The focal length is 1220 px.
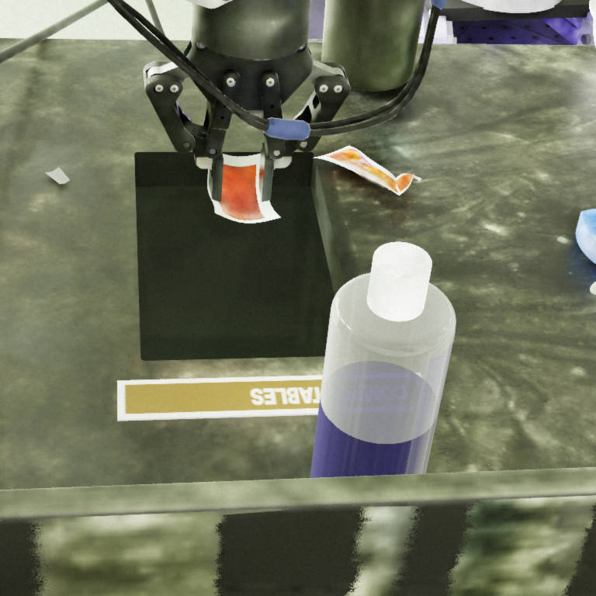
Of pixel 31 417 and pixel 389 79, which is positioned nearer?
pixel 31 417

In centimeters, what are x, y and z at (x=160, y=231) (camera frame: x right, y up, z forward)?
(-12.2, 5.9, 107.4)

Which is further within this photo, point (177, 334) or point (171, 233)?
point (177, 334)

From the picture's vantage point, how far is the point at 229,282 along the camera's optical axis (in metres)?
1.118

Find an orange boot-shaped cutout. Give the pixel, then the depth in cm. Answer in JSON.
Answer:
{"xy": [373, 171], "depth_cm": 89.7}

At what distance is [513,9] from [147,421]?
74.3 cm

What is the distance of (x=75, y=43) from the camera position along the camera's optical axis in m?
1.037

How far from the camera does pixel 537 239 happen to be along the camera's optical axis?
0.867 metres

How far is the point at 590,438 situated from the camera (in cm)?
71.6

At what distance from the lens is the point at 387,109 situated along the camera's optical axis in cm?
79.3

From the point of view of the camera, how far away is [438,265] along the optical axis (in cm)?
83.5

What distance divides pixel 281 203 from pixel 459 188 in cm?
21.1

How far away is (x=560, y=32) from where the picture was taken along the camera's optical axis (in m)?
1.347

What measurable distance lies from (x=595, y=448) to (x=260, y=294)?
0.479m

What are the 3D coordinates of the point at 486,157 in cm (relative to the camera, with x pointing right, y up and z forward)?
(14.7, 11.0, 94.7)

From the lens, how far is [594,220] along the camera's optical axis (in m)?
0.856

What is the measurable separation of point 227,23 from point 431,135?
0.890ft

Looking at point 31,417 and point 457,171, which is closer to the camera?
point 31,417
